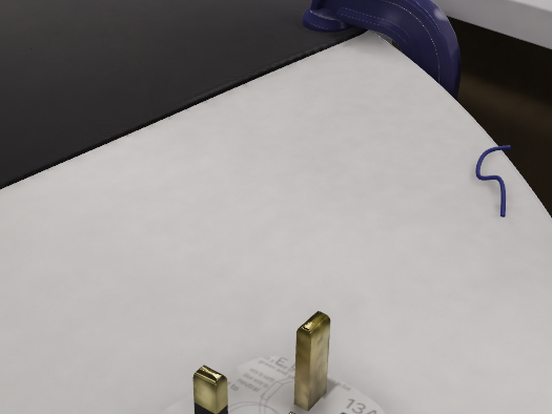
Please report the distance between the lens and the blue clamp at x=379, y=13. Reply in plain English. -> Close to 397 millimeters.
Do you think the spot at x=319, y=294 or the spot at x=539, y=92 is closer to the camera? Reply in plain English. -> The spot at x=319, y=294 is closer.
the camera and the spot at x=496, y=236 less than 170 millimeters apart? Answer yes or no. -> no
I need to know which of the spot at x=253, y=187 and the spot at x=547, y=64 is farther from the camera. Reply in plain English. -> Looks like the spot at x=547, y=64.
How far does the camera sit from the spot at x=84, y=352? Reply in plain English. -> 220 millimeters from the camera.
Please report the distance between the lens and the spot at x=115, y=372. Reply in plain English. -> Its depth is about 212 millimeters.
